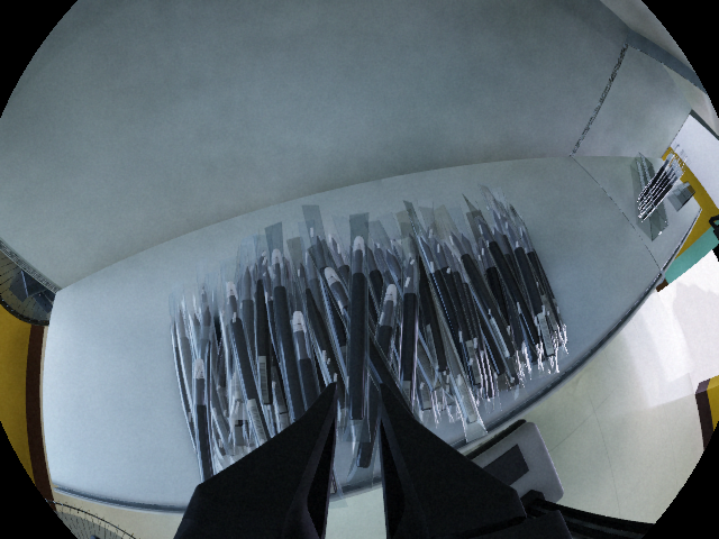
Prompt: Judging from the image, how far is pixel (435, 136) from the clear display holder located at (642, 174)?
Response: 22.4 inches

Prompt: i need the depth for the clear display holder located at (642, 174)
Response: 13.4 inches

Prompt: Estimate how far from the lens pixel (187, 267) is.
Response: 9.2 inches

